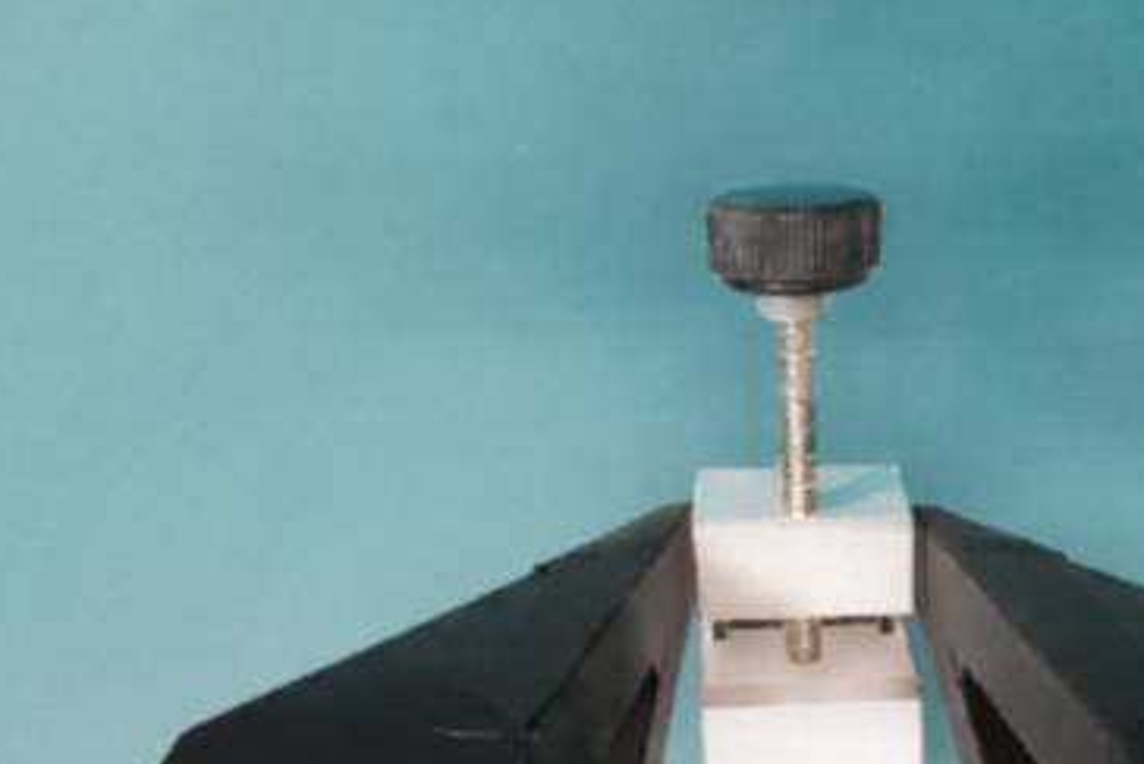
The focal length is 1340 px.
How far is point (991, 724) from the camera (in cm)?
13.6
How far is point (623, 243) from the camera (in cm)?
20.7
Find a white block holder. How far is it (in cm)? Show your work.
Position in the image: (771, 740)
Edges: (695, 578), (914, 569)
Span in the image = sqrt((914 - 695)^2 + (578 - 569)^2) = 219 px
Physical span: about 2.5 cm
Distance from the camera = focal length * physical span / span in the image = 1340 * 2.5 / 219 = 15.3 cm
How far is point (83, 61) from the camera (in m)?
0.217
